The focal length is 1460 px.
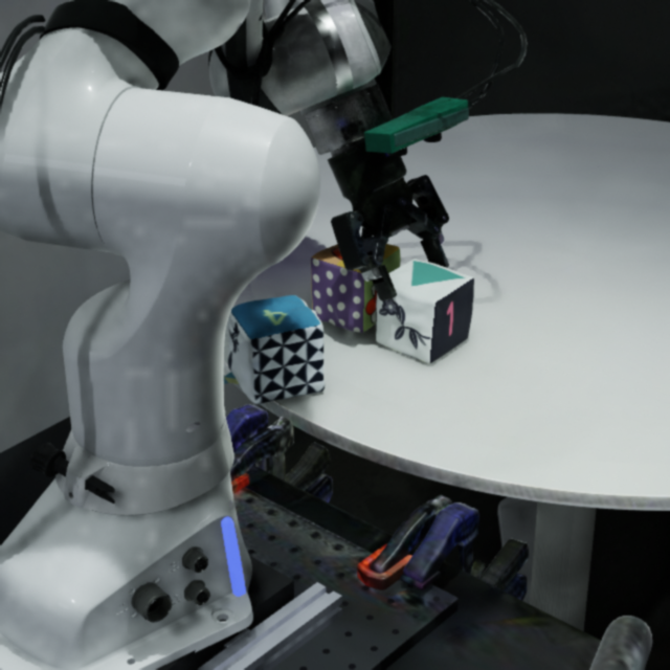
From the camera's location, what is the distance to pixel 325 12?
1.423 m

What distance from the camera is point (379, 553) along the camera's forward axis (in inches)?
46.20

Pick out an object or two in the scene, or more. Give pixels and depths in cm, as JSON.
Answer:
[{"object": "square plush toy", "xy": [282, 339], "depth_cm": 146.7}]

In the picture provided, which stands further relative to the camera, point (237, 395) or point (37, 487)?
point (237, 395)

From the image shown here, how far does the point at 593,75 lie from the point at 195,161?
163.2 cm

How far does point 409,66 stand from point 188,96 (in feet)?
5.881

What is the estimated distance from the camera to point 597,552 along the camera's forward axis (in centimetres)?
245.9

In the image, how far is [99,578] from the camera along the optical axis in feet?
3.285

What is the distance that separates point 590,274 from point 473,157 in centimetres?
38.4

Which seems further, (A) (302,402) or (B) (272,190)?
(A) (302,402)

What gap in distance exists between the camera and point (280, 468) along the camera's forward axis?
1.323 metres

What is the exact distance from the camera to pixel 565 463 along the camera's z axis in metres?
1.405

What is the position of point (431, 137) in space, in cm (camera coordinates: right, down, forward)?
(10.1, -20.6, 152.3)

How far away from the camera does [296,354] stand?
4.856 ft

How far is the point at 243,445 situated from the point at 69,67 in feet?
1.478

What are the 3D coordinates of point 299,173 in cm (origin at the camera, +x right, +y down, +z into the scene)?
(-2.2, -10.0, 90.5)

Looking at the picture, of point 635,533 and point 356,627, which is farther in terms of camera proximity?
point 635,533

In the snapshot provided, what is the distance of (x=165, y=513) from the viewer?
102.0 cm
